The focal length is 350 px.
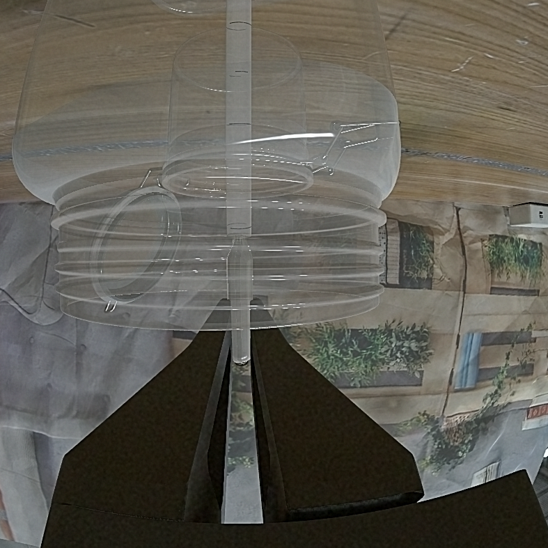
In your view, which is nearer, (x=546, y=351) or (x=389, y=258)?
(x=389, y=258)

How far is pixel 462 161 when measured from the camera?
0.371 m

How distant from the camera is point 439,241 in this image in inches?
25.14

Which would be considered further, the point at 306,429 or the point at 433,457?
the point at 433,457

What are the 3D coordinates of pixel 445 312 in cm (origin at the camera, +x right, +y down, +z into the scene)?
(33.7, 7.9, 63.6)

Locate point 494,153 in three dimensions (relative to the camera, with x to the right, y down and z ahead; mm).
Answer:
(252, -132, 331)

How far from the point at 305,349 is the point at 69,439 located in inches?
18.85

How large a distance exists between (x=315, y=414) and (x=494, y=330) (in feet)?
2.576

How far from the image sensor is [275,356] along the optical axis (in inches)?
2.88

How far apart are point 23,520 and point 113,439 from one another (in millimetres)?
914

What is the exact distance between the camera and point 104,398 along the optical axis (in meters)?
0.561

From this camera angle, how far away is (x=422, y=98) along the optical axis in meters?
0.221

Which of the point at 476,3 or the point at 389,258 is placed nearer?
the point at 476,3

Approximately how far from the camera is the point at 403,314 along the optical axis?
0.633 meters

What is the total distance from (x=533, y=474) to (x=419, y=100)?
1156 millimetres

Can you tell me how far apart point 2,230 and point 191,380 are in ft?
2.236

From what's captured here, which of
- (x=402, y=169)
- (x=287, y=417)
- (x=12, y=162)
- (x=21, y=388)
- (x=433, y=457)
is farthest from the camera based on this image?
(x=433, y=457)

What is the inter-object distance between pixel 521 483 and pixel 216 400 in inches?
2.27

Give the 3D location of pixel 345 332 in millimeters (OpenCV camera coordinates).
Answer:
(126, 103, 603)

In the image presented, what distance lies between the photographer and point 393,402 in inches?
24.63

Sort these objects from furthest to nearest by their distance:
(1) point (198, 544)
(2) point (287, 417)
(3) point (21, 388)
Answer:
(3) point (21, 388)
(2) point (287, 417)
(1) point (198, 544)

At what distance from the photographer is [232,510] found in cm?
59.9

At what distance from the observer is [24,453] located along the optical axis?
53.0 centimetres
